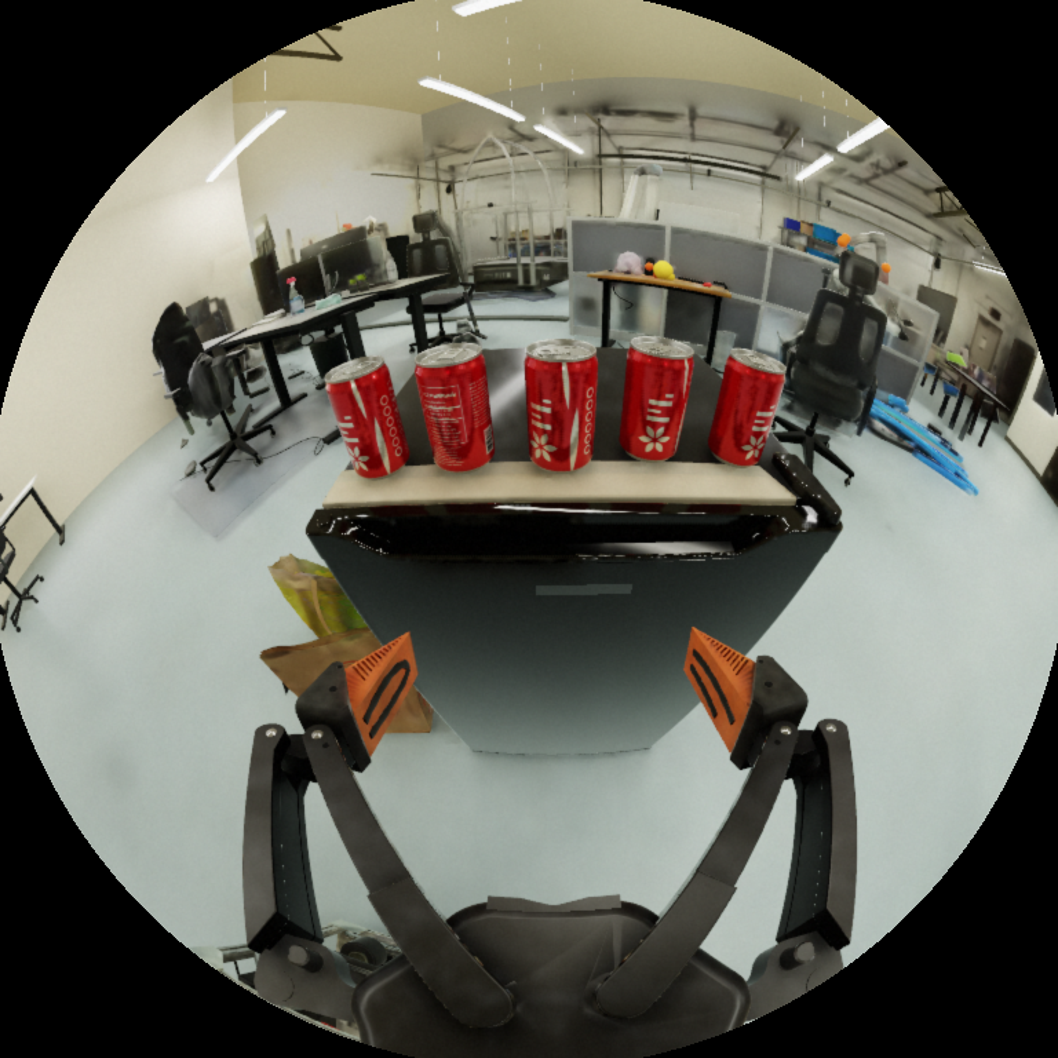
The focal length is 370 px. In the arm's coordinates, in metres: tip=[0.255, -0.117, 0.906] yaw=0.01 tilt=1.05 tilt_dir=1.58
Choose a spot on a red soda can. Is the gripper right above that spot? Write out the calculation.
Red soda can: at (378, 429)
Spot straight below the gripper: (548, 785)
Offset right in the picture: about -0.136 m
Offset up in the picture: about 0.157 m
Picture right, in the arm's axes = (cos(yaw), sin(yaw)) = (cos(0.01), sin(0.01)) = (1.000, 0.010)
Picture up, in the arm's axes = (-sin(yaw), cos(yaw)) = (-0.010, 1.000)
Move = offset right * picture right + offset up * picture up = -0.136 * (1.000, 0.010) + 0.157 * (-0.010, 1.000) = (-0.138, 0.156) m
Goal = tip + move = (0.255, -0.117) + (-0.138, 0.156) = (0.117, 0.039) m
Length of the move = sqrt((-0.138)^2 + 0.156^2) = 0.208 m
Lined up (within 0.02 m)? 0.208 >= 0.02, so no
